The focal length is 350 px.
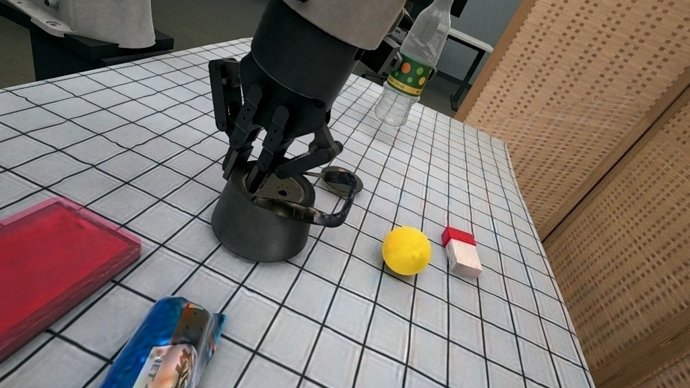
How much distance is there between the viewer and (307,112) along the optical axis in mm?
273

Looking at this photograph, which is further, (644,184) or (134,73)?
(644,184)

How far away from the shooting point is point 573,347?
38.4cm

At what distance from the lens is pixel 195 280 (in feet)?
0.93

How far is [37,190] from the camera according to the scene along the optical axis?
301 millimetres

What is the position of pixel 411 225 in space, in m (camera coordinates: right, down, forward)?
(0.087, 0.042, 0.464)

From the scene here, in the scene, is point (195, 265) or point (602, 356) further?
point (602, 356)

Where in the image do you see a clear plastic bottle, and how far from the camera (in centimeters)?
(414,56), 55.2 centimeters

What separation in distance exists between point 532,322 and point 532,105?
801 millimetres

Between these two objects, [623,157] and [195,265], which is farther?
[623,157]

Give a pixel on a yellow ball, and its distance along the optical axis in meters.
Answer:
(401, 251), 0.351 meters

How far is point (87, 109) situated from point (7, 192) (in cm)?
16.4

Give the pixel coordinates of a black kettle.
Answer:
[265, 236]

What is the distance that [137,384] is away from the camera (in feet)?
0.60

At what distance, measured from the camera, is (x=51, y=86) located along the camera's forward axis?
0.43 m

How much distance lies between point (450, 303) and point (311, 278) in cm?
15.2

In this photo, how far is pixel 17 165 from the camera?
1.036 feet

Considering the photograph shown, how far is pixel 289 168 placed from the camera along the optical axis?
300 mm

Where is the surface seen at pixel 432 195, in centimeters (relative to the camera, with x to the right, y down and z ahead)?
(13.7, 0.2, 55.7)

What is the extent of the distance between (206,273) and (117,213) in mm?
100
